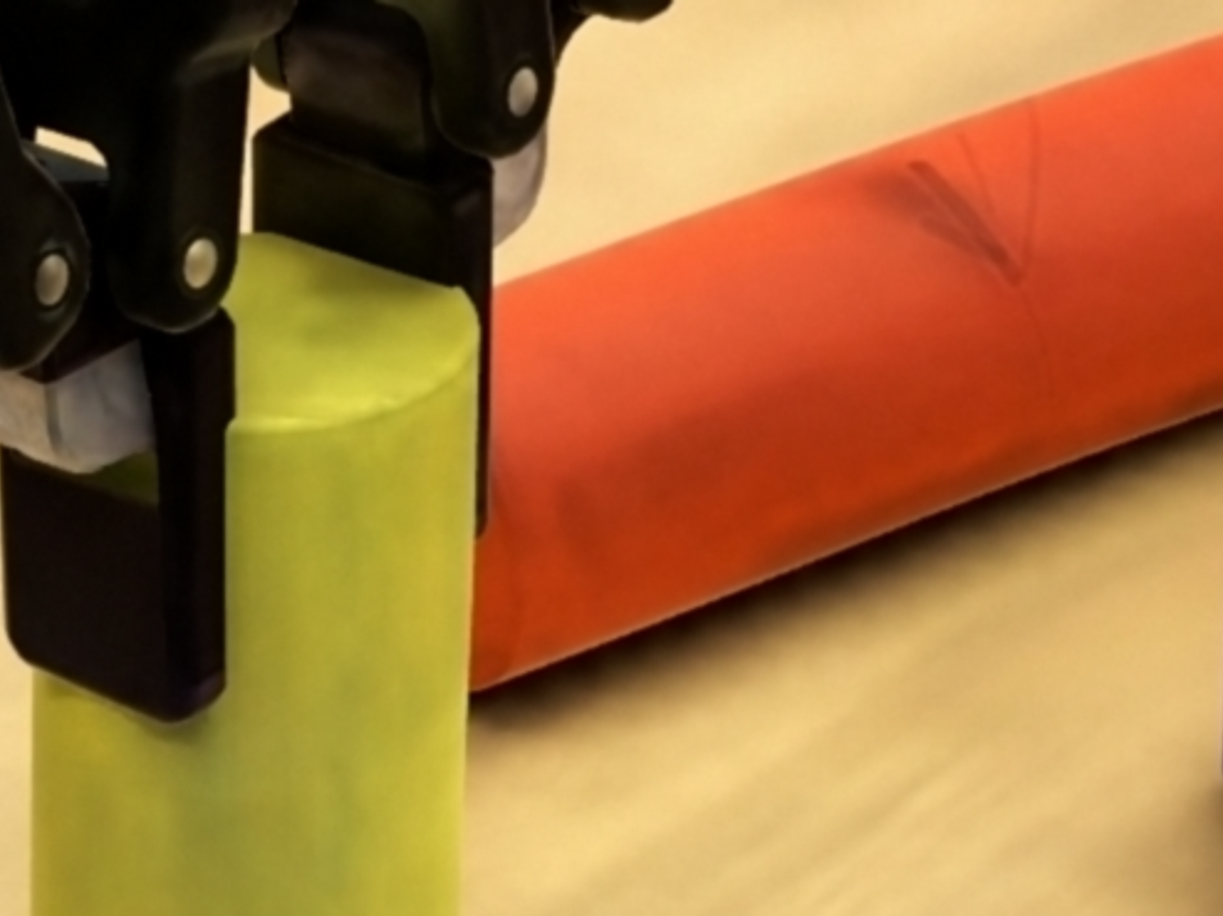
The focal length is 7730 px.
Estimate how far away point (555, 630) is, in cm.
79.8
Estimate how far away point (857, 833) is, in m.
0.787
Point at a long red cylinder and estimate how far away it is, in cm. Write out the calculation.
Position in the image: (1187, 201)
Edge pixels: (903, 138), (1029, 474)
Apparent span = √((1029 - 903)² + (474 - 138)²) = 359 px
Physical span ≈ 3.9 cm
Depth = focal length · physical span / apparent span = 7730 · 3.9 / 359 = 84.0 cm
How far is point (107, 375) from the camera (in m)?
0.637
